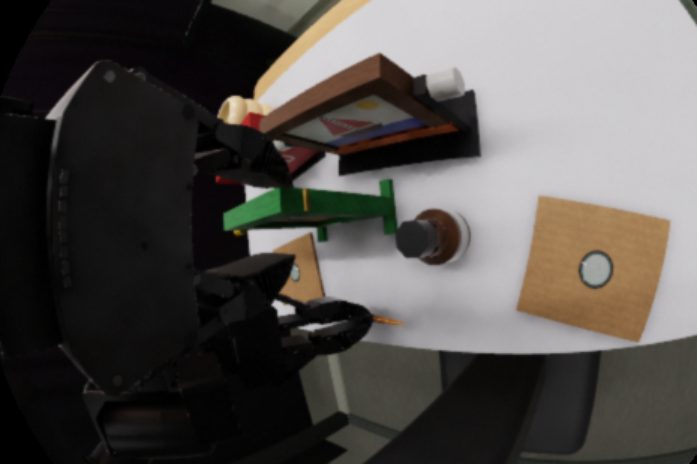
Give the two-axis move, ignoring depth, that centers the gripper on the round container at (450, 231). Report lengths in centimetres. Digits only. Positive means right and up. (+12.3, -1.0)
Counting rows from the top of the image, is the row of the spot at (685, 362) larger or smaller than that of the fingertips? larger
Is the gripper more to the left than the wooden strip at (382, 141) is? yes
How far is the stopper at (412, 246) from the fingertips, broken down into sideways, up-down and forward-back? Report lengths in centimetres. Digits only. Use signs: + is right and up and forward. (+9.1, -2.1, +4.5)
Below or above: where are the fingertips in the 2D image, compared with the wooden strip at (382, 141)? below
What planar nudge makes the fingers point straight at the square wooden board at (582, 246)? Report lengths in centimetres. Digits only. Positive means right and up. (+23.5, -1.9)
